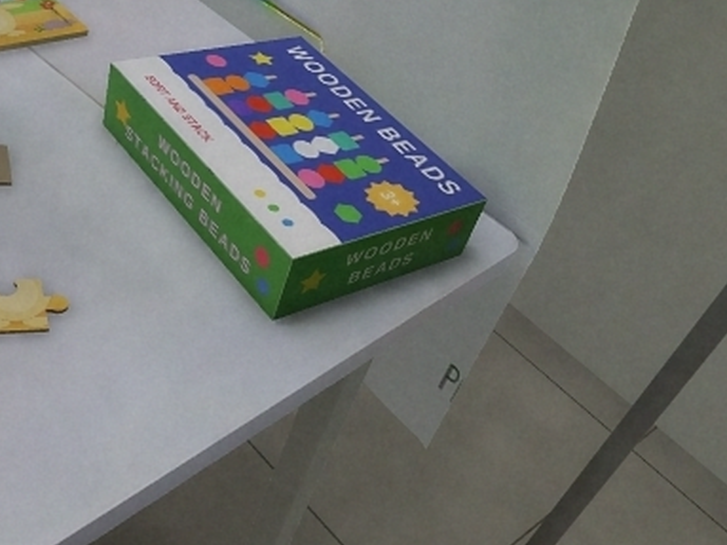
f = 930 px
Could you check if point (268, 266) is closer to the camera than 29 cm?
a: No b: Yes
=> a
distance from camera to point (166, 534)?
a: 184 cm b: 128 cm
=> b
how far between point (555, 310) and point (593, 156)
a: 32 cm b: 16 cm
=> a
Could you tell me how far apart point (268, 266) and point (579, 169) really are?
a: 77 cm b: 124 cm
=> b
Point (593, 156) vs point (682, 369), which is nearer the lens?
a: point (682, 369) b: point (593, 156)
=> a
How far into the scene is point (579, 169), counting from the camera?
a: 118 cm b: 172 cm
=> b
In terms of depth, which comes first from the camera: point (183, 192) or point (555, 310)?
a: point (183, 192) b: point (555, 310)
=> a
